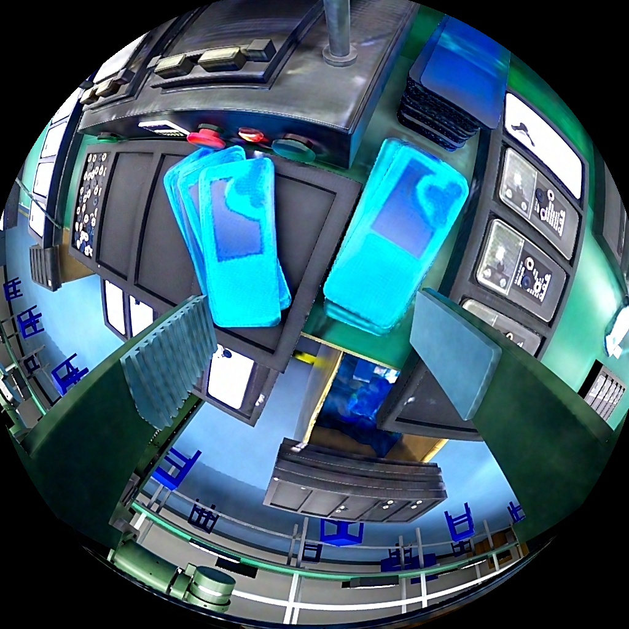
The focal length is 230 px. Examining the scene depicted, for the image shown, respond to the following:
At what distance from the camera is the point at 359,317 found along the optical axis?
0.218 metres

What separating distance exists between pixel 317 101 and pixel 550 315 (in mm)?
351

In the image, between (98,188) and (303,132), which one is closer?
(303,132)

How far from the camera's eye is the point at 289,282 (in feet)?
0.724

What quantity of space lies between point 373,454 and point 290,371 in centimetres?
61.2

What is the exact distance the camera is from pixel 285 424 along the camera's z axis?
1352 mm

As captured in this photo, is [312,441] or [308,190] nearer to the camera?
[308,190]

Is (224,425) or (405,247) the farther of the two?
(224,425)

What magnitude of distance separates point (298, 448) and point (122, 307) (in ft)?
1.799

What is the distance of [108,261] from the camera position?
0.241 m

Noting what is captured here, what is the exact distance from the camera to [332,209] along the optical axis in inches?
7.29

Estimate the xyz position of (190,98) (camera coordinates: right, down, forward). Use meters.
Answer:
(-0.093, -0.162, 0.095)

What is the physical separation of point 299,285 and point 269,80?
0.578ft

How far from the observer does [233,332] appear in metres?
0.246

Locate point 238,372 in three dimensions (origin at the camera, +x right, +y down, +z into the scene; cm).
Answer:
(-13.1, 9.9, 36.4)

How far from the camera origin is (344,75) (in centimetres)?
8.5

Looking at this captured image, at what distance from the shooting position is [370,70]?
0.265ft
